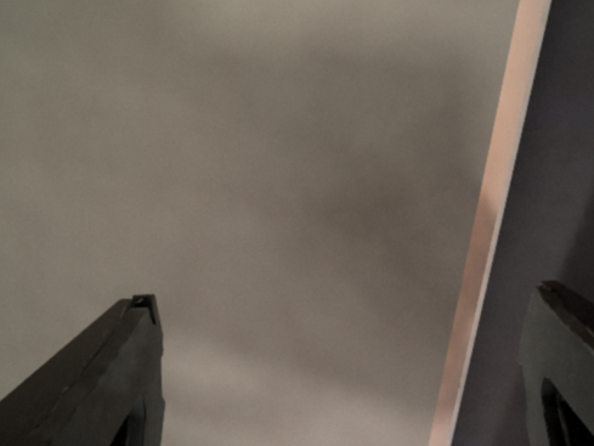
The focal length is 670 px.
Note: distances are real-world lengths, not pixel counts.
Input: How much distance lies between point (396, 334) and point (46, 94), point to point?
Output: My estimate is 8.5cm.
Input: Find the depth of point (103, 422).
Output: Maybe 7.5cm.
Input: In this picture, how far from the camera is point (46, 94)?
Output: 13.8cm from the camera.
Input: Now find how far point (256, 277) is from point (103, 422).
Output: Roughly 6.1cm in a straight line.
